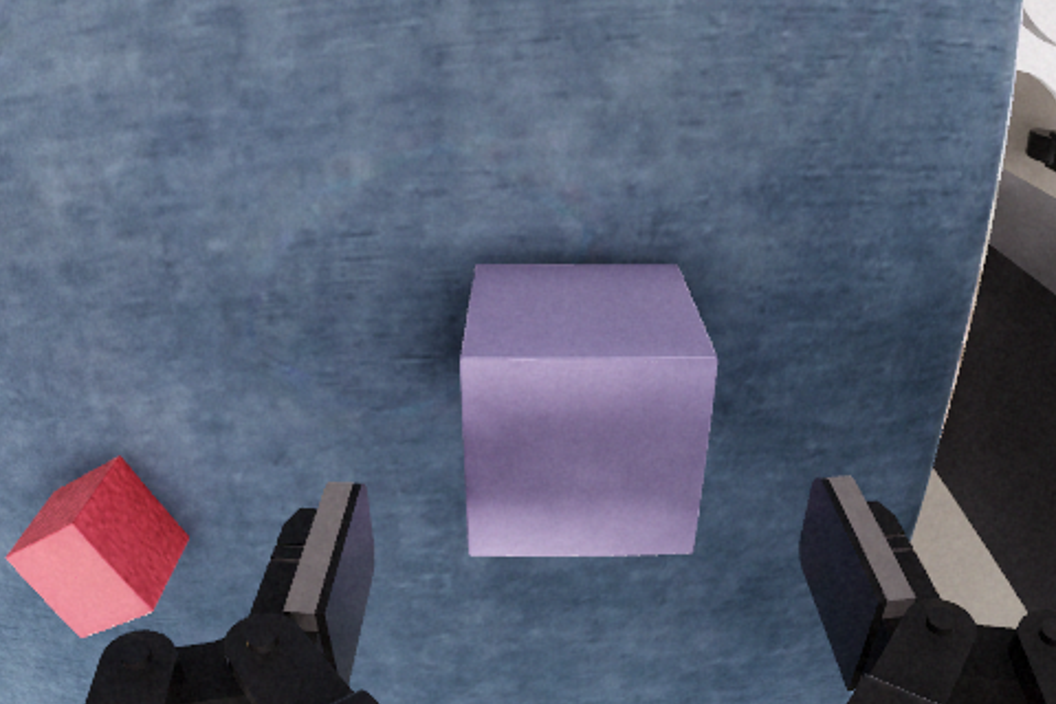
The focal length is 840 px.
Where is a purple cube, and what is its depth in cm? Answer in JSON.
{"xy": [546, 366], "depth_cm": 15.9}
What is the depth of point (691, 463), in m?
0.168
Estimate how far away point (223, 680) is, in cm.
10.7
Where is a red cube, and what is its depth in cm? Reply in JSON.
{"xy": [82, 568], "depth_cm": 20.1}
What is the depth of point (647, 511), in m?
0.172
